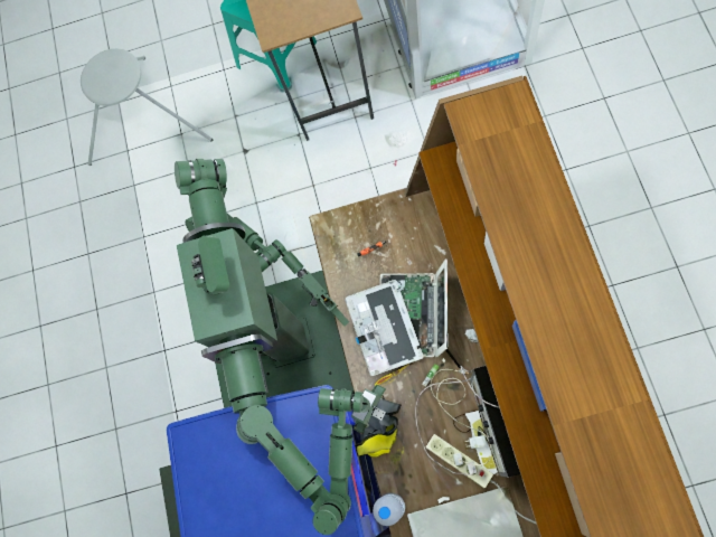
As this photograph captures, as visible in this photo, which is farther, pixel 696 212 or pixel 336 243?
pixel 696 212

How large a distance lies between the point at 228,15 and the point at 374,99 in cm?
82.3

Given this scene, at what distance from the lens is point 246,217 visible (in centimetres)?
346.7

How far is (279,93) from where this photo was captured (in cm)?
363.9

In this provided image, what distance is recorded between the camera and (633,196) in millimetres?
3247

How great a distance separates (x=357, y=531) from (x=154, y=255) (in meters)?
2.00

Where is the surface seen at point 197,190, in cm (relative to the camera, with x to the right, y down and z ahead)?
(-50.5, -24.5, 216.6)

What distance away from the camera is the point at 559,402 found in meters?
1.72

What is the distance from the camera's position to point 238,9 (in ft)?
10.68

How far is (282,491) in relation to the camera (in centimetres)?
201.1

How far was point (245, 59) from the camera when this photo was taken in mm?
3721

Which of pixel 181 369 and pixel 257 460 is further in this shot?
pixel 181 369

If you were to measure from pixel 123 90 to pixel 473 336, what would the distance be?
2030 mm

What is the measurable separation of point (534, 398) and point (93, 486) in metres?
2.21

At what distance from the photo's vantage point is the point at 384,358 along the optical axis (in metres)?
2.41

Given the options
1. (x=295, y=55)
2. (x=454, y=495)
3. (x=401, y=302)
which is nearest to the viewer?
(x=454, y=495)

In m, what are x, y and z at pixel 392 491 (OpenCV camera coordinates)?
(0.114, 0.747, 2.303)
